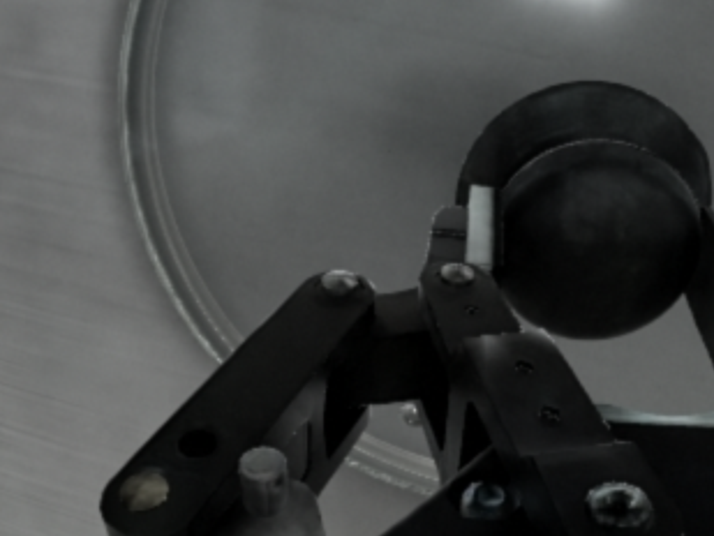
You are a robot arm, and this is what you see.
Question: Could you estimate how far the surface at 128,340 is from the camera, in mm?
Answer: Roughly 253 mm

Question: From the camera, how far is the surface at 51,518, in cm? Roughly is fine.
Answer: Roughly 31 cm

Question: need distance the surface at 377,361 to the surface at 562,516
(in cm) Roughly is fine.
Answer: Roughly 5 cm

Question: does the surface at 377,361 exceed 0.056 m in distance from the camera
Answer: Yes

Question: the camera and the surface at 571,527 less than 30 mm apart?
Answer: No

